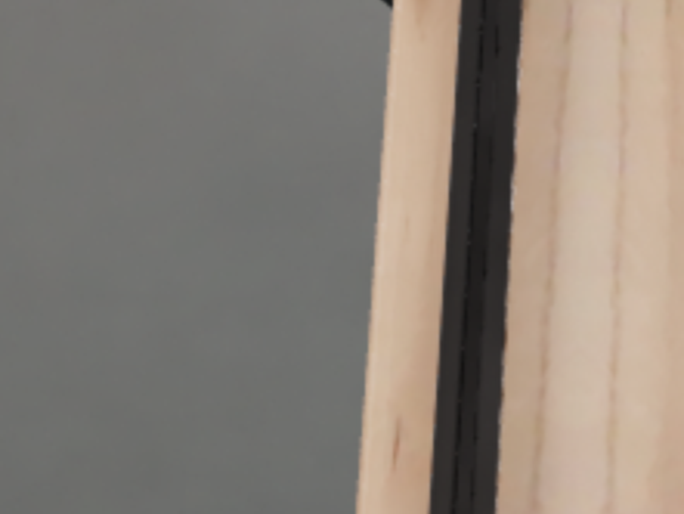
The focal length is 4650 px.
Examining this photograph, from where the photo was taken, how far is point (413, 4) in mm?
1509

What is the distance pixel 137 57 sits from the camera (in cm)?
255.0

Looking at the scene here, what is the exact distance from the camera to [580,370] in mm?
1424

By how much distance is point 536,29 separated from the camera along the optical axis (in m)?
1.502

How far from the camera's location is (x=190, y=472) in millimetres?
2391

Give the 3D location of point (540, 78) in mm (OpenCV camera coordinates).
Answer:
(63, -57, 1490)

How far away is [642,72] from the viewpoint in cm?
149.1

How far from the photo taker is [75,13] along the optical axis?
2.569 m

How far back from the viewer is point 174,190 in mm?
2496

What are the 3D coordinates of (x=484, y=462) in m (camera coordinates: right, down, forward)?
(0.042, 0.061, 1.381)

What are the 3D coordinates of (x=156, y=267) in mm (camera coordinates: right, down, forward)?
(-98, 6, 2467)

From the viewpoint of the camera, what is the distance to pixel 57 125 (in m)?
2.524
